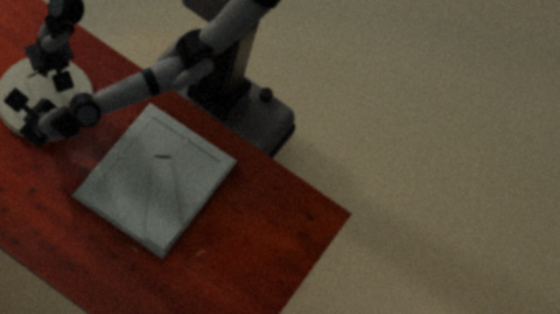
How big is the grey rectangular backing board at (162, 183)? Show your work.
True span ~ 20.0 cm
Endpoints: (124, 151), (186, 203)
Span in pixels = sqrt((186 - 124)**2 + (203 - 151)**2) = 81 px
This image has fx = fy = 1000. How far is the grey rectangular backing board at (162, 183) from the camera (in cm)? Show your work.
Distance = focal length * true span / span in pixels = 1000 * 20.0 / 81 = 246.9 cm
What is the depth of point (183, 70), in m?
2.22
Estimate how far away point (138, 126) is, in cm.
245.3
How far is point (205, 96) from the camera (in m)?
3.07
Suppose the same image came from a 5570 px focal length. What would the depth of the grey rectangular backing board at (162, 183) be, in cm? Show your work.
Distance = focal length * true span / span in pixels = 5570 * 20.0 / 81 = 1375.3 cm
